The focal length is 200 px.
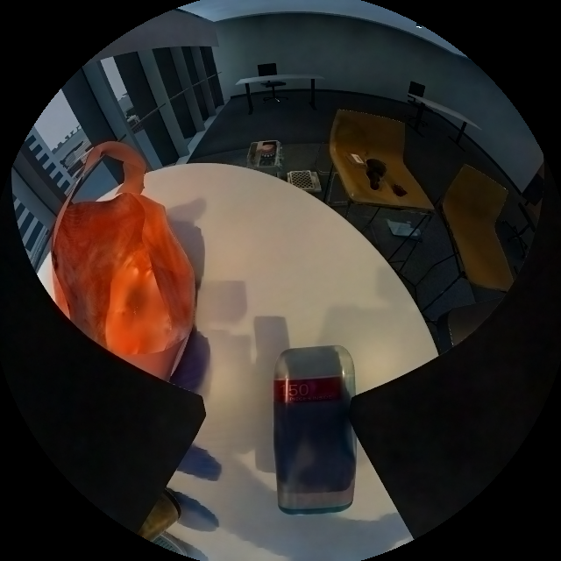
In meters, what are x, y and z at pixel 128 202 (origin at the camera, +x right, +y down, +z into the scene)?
(-0.183, -0.093, 0.181)

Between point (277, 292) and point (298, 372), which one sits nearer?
point (298, 372)

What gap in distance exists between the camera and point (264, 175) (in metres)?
0.24

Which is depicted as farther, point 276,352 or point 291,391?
point 276,352

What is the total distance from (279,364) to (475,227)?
1.11 m

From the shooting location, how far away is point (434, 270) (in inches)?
51.17

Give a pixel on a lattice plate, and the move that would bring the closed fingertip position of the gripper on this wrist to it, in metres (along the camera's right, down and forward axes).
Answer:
(304, 180), offset (0.232, -1.012, 1.677)

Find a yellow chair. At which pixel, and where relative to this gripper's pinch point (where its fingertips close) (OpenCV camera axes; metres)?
[476,204], offset (0.932, -0.414, 0.508)

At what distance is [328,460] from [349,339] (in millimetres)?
93

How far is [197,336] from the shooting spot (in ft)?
0.51

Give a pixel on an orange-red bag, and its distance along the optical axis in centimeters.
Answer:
[102,289], 18.6 centimeters

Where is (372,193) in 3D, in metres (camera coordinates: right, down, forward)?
(0.364, -0.346, 0.690)

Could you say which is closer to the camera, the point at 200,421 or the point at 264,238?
the point at 200,421

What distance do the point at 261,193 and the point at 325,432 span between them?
0.758 ft

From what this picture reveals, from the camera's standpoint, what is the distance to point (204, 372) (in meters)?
0.14

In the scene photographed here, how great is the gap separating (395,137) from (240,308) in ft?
3.65

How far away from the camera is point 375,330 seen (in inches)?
5.61

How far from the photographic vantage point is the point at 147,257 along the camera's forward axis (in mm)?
199

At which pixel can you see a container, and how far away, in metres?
[320,464], 0.061 metres

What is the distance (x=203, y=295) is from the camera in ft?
0.56

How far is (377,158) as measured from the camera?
0.81 metres
